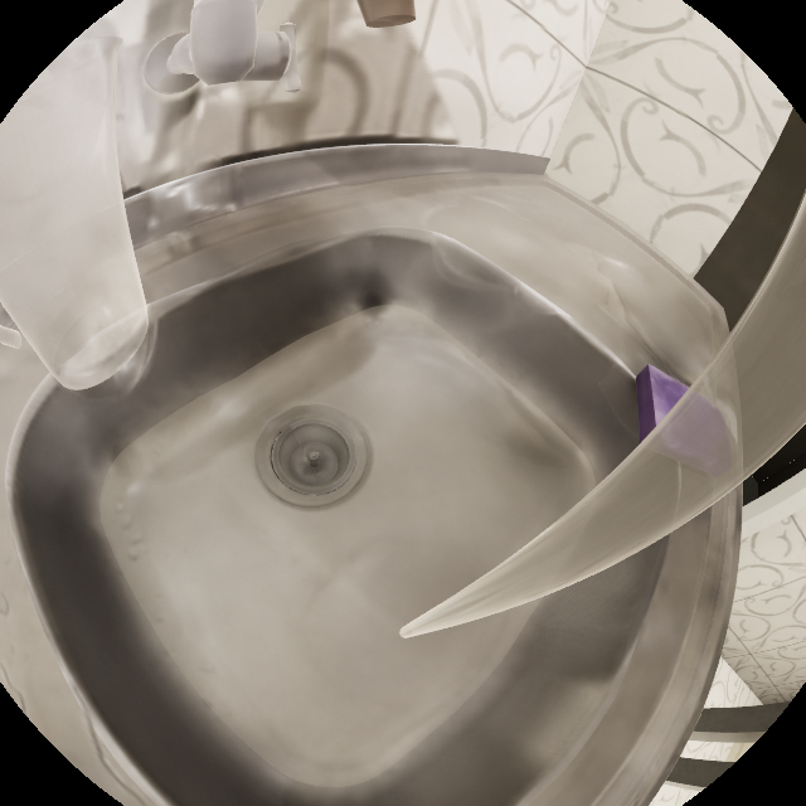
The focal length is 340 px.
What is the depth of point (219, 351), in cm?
24.9
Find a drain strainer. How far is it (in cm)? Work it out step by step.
Position in the image: (325, 447)
Opposite edges: (272, 457), (356, 457)
Apparent size = 356 − 272 = 84 px
Physical size ≈ 7.1 cm
Depth = focal length × physical size ÷ apparent size = 340 × 7.1 ÷ 84 = 28.7 cm
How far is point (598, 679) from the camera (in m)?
0.112
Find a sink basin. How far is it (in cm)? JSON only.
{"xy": [251, 319], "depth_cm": 25.9}
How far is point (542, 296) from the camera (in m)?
0.275
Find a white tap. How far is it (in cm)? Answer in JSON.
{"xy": [237, 62], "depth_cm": 7.0}
